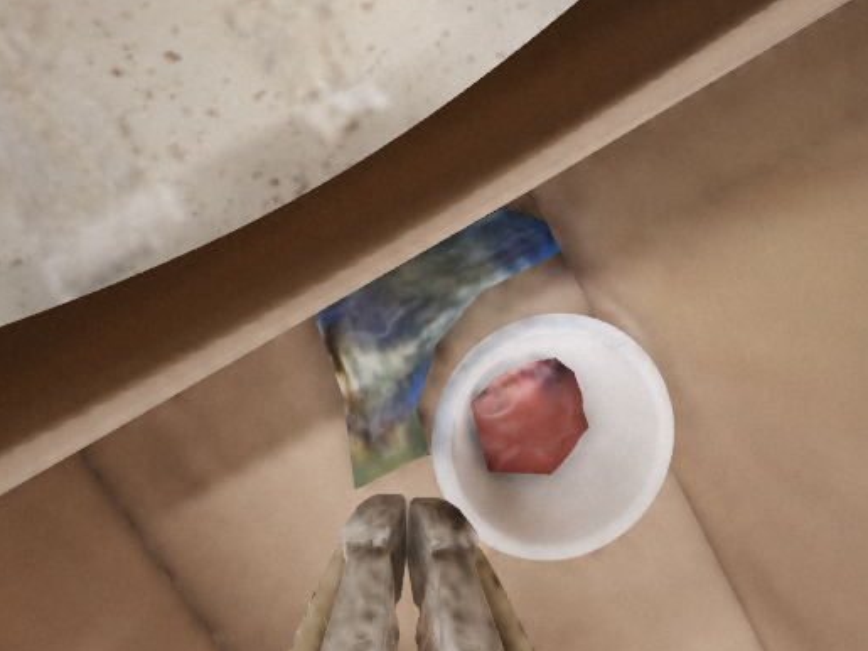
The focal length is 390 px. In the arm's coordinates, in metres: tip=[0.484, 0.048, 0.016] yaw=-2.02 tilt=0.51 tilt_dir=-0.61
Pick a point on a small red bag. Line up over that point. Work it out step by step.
Small red bag: at (541, 430)
Where the gripper would land: (385, 390)
Gap right in the image ≈ 0.096 m
Gap up in the image ≈ -0.029 m
Image right, in the arm's axes = (cos(yaw), sin(yaw)) = (cos(-2.02), sin(-2.02)) = (-0.434, -0.901)
Image up, in the arm's axes = (-sin(yaw), cos(yaw)) = (0.901, -0.434)
Move = gap right × image right + gap up × image up = 0.096 × (-0.434, -0.901) + (-0.029) × (0.901, -0.434) = (-0.068, -0.074) m
Goal = tip + move = (0.484, 0.048) + (-0.068, -0.074) = (0.416, -0.026) m
Distance to move = √((-0.068)² + (-0.074)²) = 0.100 m
Already lined up (within 0.02 m)? 0.100 ≥ 0.02, so no
